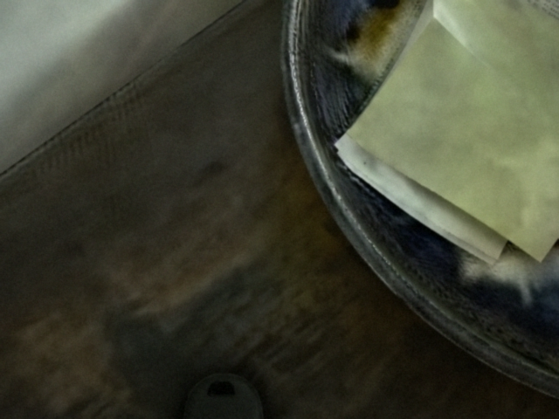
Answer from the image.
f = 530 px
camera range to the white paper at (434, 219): 21.8 cm
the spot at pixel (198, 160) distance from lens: 24.4 cm
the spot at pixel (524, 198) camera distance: 22.0 cm
